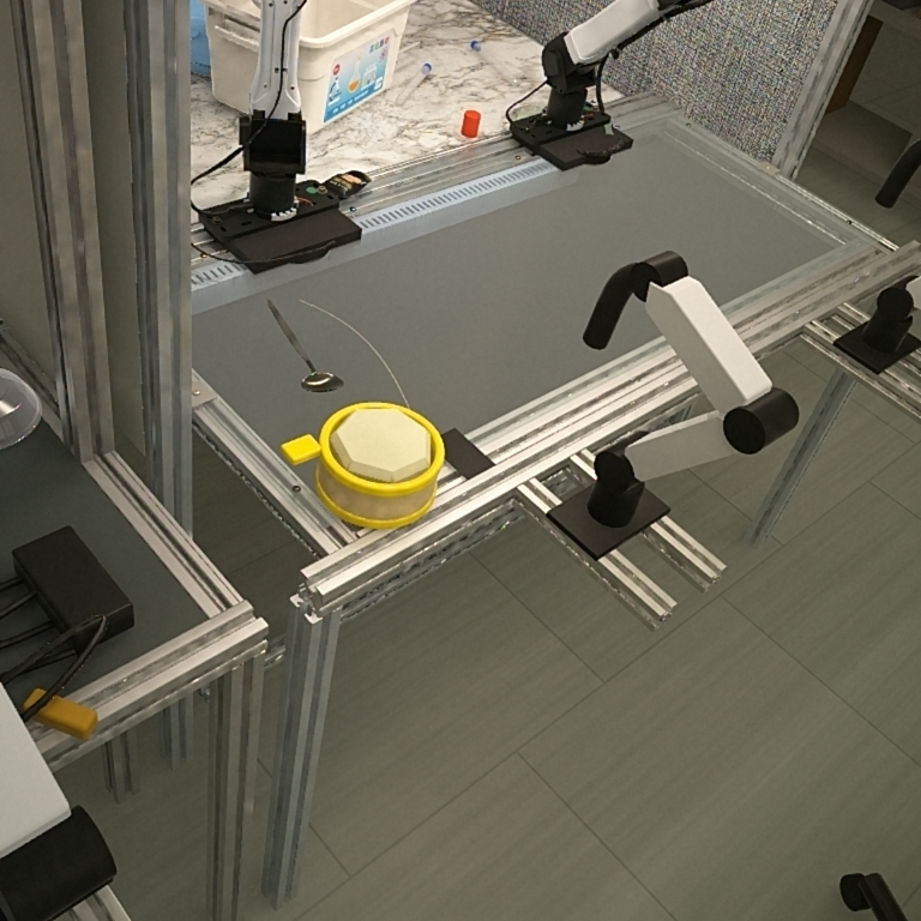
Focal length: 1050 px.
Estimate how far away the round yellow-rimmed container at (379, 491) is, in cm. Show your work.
Real size ≈ 14.5 cm
Opposite edges: (335, 412), (421, 516)
Apparent size = √((421 − 335)² + (516 − 412)²) = 135 px
Distance from the camera = focal length × real size / apparent size = 1050 × 14.5 / 135 = 112.8 cm
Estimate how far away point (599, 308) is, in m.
1.07
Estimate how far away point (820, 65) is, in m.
1.77
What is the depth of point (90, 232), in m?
0.94
